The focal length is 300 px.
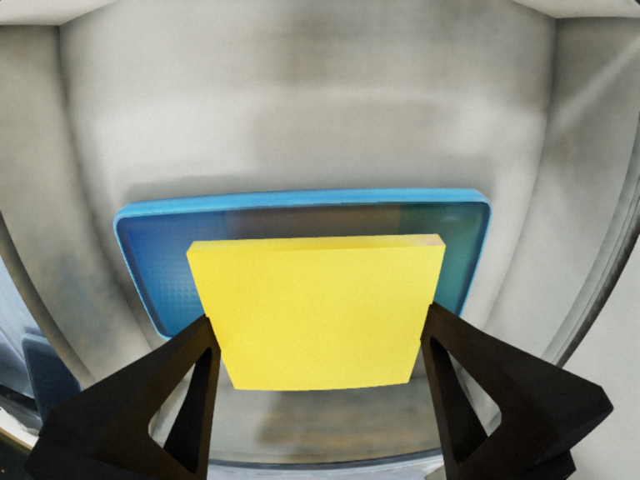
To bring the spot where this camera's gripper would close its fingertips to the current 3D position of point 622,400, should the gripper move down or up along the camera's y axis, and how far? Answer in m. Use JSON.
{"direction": "down", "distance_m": 0.037}

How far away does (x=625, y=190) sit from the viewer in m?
0.070

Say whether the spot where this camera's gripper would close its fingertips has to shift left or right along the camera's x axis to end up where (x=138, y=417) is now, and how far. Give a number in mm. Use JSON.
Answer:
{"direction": "left", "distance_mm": 42}

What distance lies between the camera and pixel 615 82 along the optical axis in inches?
2.41

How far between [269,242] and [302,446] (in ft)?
0.457

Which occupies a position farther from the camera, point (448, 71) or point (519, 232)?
point (519, 232)

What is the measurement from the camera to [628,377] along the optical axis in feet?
0.222

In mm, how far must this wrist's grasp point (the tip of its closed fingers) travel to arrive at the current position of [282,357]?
22

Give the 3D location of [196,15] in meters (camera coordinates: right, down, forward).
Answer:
(-0.045, -0.082, 0.083)

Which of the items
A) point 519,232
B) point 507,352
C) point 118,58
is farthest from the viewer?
point 519,232

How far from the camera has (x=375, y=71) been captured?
0.322ft

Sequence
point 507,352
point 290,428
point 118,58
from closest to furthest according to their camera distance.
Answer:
point 507,352 < point 118,58 < point 290,428

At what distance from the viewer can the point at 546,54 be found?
90 mm

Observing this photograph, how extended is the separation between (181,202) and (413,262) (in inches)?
3.64

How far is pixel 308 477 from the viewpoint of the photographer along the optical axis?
0.715 ft

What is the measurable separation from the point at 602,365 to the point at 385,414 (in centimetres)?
13.6

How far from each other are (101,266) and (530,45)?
0.229 meters

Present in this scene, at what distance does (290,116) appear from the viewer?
10.6cm

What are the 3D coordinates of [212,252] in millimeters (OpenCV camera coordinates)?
(-33, 4, 90)

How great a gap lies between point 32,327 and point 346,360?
10.81 inches

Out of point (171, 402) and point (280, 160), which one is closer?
point (280, 160)

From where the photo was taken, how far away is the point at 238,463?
200 mm

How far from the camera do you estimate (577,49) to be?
0.246ft

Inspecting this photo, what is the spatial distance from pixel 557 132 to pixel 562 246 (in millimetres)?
51

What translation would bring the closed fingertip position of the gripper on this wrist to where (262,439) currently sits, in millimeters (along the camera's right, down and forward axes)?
(-36, 94, 44)

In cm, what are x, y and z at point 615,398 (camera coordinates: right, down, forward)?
(12.7, 6.8, 7.2)

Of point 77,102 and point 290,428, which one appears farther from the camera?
point 290,428
